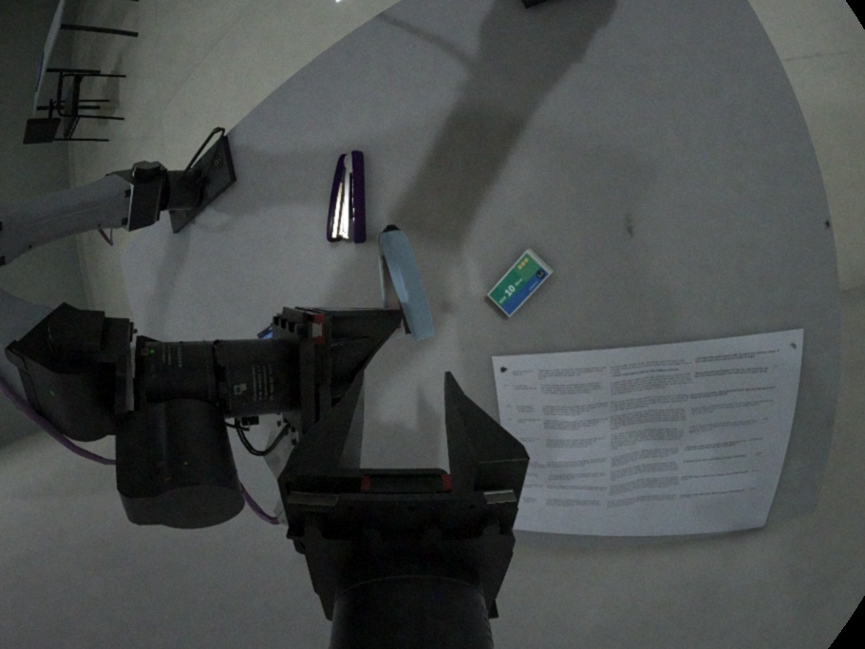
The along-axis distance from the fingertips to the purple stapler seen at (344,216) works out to 0.201 m.
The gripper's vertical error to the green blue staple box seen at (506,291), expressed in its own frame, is 0.029 m up.
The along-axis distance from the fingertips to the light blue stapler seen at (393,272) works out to 0.108 m.
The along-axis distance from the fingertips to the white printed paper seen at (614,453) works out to 0.052 m.
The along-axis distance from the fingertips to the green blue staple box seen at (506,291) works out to 0.112 m.
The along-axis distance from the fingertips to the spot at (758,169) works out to 0.022 m.
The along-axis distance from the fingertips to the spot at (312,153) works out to 0.248 m.
